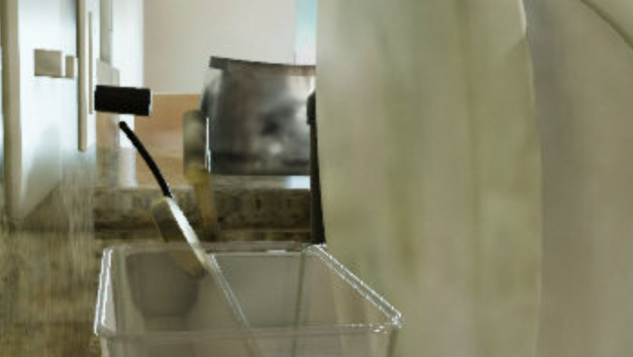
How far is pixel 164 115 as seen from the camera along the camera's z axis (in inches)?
49.53

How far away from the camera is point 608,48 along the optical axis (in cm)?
17.5

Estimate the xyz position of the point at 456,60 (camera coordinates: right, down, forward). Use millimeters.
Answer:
(35, -29, 203)

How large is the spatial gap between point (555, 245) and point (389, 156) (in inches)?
3.03

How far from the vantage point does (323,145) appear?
1.371 feet

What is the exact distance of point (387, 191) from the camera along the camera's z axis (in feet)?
0.937

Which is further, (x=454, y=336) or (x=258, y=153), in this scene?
(x=258, y=153)

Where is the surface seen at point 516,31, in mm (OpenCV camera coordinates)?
(48, -35, 193)

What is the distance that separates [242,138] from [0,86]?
535 millimetres

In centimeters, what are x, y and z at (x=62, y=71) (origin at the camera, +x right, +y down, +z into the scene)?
(-9.3, -3.9, 30.6)

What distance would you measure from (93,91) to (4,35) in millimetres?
285

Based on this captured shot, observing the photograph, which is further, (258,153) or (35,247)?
(258,153)

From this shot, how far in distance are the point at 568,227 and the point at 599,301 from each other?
0.83 inches

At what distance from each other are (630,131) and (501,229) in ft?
0.125

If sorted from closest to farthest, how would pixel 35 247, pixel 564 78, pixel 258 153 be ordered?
pixel 564 78, pixel 35 247, pixel 258 153

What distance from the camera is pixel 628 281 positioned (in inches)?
7.37

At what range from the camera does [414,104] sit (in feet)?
0.798

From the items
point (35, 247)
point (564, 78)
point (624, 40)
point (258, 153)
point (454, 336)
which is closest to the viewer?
point (624, 40)

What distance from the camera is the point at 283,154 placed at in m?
0.818

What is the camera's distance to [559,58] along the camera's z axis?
0.197m

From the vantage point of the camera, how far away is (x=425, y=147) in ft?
0.770

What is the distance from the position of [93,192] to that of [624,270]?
54.6 centimetres
